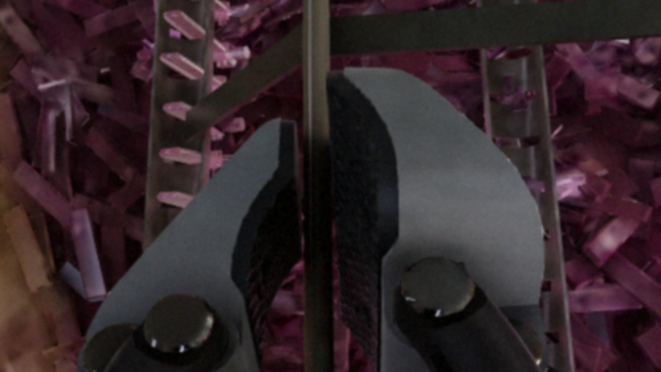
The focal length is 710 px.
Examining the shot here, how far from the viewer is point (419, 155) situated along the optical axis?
0.278ft

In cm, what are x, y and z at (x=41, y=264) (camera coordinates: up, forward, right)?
(-2.5, 23.2, -9.4)

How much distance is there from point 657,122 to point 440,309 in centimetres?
13.3

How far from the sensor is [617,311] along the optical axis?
0.592ft

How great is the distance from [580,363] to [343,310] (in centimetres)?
7.0

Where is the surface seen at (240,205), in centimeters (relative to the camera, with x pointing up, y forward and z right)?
(-0.3, 10.4, -1.3)

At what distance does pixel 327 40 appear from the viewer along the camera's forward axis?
13.2 centimetres

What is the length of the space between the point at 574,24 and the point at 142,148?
5.90 inches

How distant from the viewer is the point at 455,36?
0.437 feet

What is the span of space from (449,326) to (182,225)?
0.045m

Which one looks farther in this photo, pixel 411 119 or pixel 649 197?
pixel 649 197

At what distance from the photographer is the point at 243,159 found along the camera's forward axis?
11.1 cm

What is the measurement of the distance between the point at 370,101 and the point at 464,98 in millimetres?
108

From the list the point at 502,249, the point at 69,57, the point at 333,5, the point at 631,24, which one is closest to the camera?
the point at 502,249

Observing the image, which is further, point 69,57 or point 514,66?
point 69,57

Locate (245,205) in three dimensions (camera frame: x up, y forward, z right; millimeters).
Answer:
(-3, 104, -12)

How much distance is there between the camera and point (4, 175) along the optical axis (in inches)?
9.50

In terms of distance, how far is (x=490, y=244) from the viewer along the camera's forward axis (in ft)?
0.280

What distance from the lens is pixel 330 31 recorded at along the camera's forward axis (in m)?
0.137

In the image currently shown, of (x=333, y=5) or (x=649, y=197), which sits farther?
(x=333, y=5)

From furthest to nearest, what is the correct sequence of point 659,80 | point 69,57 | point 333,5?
point 69,57 > point 333,5 > point 659,80

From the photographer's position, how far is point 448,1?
0.700 feet
